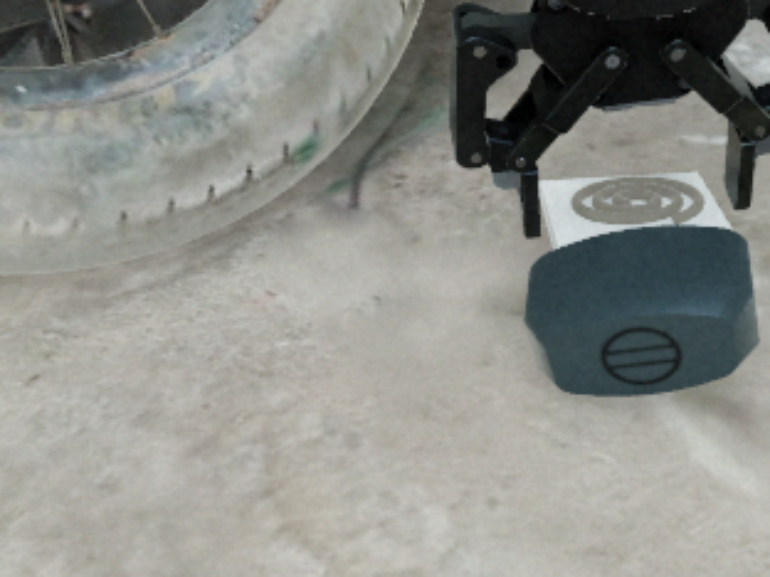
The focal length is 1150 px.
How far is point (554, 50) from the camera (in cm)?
43.4
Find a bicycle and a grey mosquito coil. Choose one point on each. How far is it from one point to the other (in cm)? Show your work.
Bicycle: at (317, 35), depth ≈ 54.6 cm
Grey mosquito coil: at (642, 188), depth ≈ 53.3 cm
Difference in the image plane ≈ 17.1 cm
Depth difference = 54.6 - 53.3 = 1.3 cm
Straight-line distance = sqrt(difference in the image plane^2 + depth difference^2) = sqrt(17.1^2 + 1.3^2) = 17.1 cm
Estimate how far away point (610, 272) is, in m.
0.45
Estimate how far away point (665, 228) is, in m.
0.46
